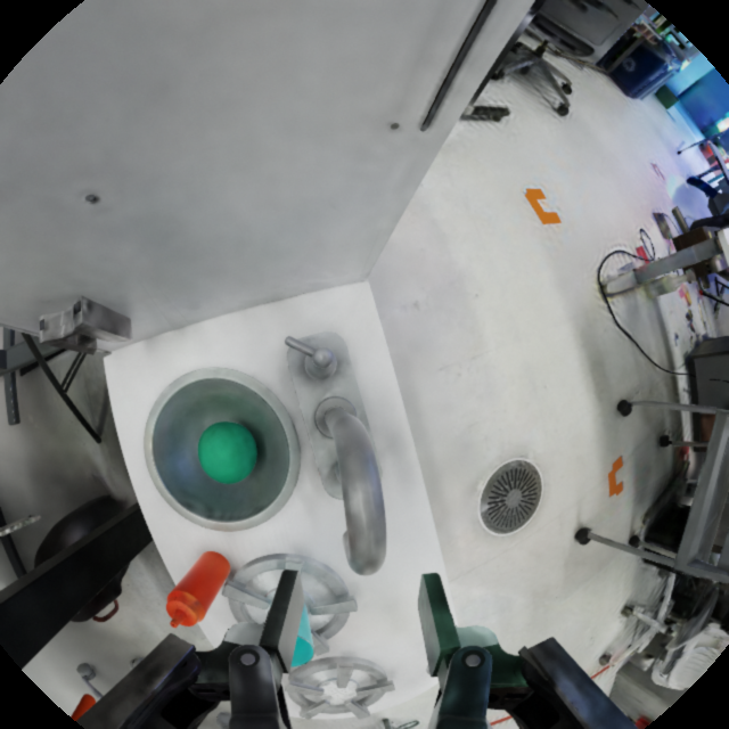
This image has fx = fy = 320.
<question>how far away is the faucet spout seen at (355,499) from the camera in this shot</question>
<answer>13.6 cm</answer>
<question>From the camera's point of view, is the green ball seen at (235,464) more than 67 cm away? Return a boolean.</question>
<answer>False</answer>
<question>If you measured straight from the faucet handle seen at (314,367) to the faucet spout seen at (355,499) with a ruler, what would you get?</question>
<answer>13.5 cm</answer>
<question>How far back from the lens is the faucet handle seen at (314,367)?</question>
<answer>25.2 cm</answer>
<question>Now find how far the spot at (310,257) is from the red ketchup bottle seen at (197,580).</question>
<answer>28.7 cm</answer>
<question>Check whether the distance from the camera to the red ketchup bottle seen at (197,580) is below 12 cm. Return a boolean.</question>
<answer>False</answer>
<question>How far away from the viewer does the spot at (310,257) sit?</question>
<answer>22.5 cm</answer>
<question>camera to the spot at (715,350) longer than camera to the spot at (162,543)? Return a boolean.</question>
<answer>True</answer>
